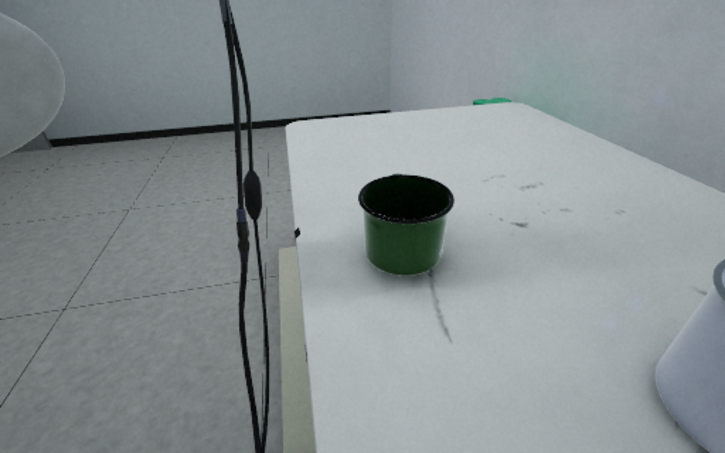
Input: What's the camera depth reading for the spot at pixel (620, 300), in inches? Format: JSON
Output: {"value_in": 13.1}
Input: Is the spot at pixel (27, 327) farther from the camera than the spot at pixel (500, 249), or is it the other way around? Format: JSON
Output: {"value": "spot at pixel (27, 327)"}
Input: The green mug at (411, 228) to the spot at pixel (27, 327), how far, in inches? Format: JSON
Output: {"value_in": 51.9}
Input: From where the camera stands, is the spot at pixel (717, 74) or the green mug at (411, 228) closer? Format: JSON
Output: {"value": "green mug at (411, 228)"}
Input: What's the distance to the spot at pixel (113, 428) from the camera position, in inches? Format: JSON
Output: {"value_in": 31.7}
Input: From where this photo was taken, how far away is the spot at pixel (521, 281), in inches? Format: JSON
Output: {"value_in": 14.1}
Input: what is distance of the spot at pixel (371, 276) to the camera
(Unit: inches) Format: JSON
Output: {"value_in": 14.5}
Input: Straight-line distance, the spot at pixel (371, 276) to the spot at pixel (620, 300), in inches? Format: JSON
Output: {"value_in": 9.4}
